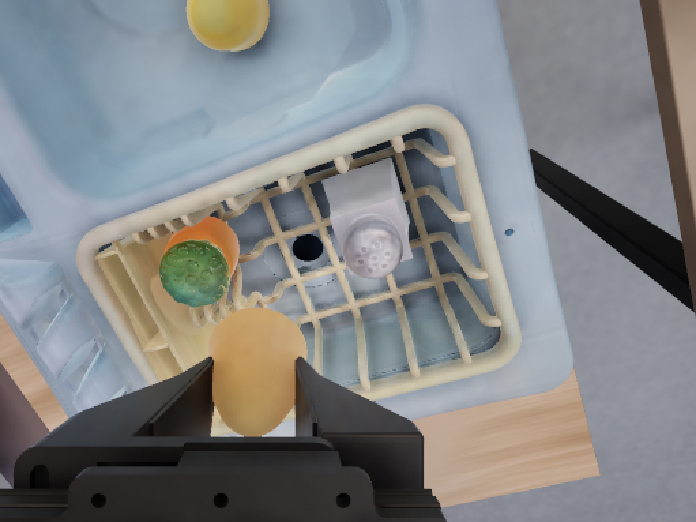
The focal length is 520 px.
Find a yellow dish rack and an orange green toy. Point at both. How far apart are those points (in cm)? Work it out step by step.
Yellow dish rack: pixel (175, 338), depth: about 26.4 cm
Orange green toy: pixel (191, 274), depth: about 23.5 cm
Difference across the image: about 3.6 cm
Depth difference = 26.4 - 23.5 = 2.9 cm
Distance = sqrt(difference across the image^2 + depth difference^2) = sqrt(3.6^2 + 2.9^2) = 4.6 cm
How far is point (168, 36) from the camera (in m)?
0.258
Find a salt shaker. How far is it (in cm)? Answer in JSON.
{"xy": [379, 229], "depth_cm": 20.6}
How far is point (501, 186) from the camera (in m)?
0.221
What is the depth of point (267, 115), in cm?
24.9
